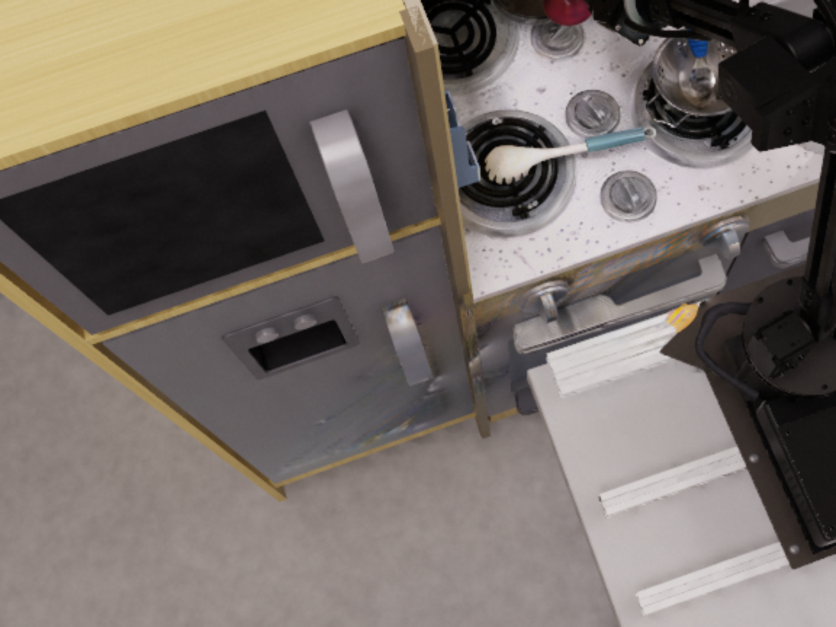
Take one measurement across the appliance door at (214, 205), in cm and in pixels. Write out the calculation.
Actual size ≈ 28.6 cm
Opposite edges: (13, 272), (422, 136)
Size in the image = √((422 - 13)² + (272 - 136)²) = 431 px
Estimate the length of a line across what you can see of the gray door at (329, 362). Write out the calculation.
Actual size ≈ 28.6 cm
Opposite edges: (187, 412), (457, 319)
Size in the image = √((457 - 187)² + (412 - 319)²) = 286 px
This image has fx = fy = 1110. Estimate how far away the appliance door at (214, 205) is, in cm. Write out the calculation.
Depth = focal length · actual size / size in the image = 1110 · 28.6 / 431 = 73.7 cm
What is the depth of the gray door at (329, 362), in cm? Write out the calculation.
Depth = focal length · actual size / size in the image = 1110 · 28.6 / 286 = 111.0 cm
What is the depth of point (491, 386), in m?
1.383
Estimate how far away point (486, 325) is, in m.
1.152
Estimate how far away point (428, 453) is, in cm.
162.4
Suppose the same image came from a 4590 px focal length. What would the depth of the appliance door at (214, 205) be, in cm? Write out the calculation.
Depth = focal length · actual size / size in the image = 4590 · 28.6 / 431 = 304.6 cm
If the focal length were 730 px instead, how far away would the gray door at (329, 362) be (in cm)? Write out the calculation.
Depth = focal length · actual size / size in the image = 730 · 28.6 / 286 = 73.0 cm
